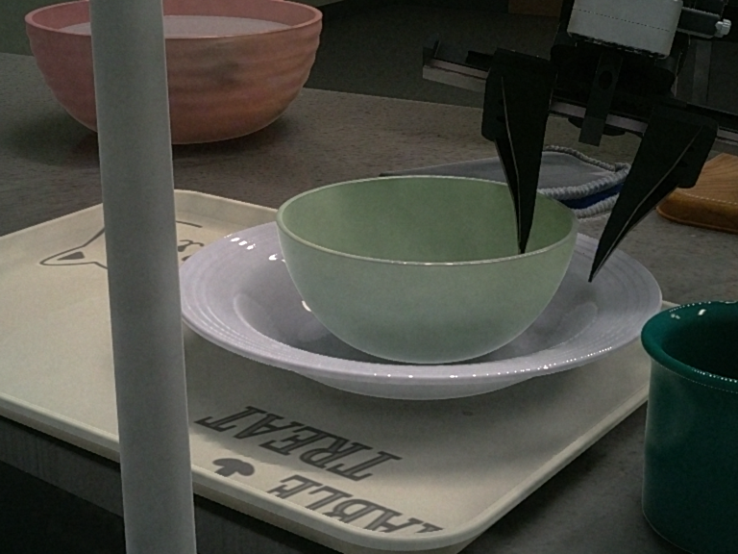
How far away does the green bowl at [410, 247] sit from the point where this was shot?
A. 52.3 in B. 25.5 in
B
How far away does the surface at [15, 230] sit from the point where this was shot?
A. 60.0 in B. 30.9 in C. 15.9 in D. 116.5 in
B
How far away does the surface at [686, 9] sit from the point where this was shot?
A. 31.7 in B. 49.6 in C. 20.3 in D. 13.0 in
C
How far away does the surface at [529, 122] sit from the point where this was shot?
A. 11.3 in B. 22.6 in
B
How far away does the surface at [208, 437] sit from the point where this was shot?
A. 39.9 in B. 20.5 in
B
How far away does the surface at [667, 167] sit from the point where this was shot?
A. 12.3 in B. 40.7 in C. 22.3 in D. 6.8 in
C
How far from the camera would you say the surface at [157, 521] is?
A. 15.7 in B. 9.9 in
A
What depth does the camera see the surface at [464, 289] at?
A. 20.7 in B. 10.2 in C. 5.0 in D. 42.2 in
A
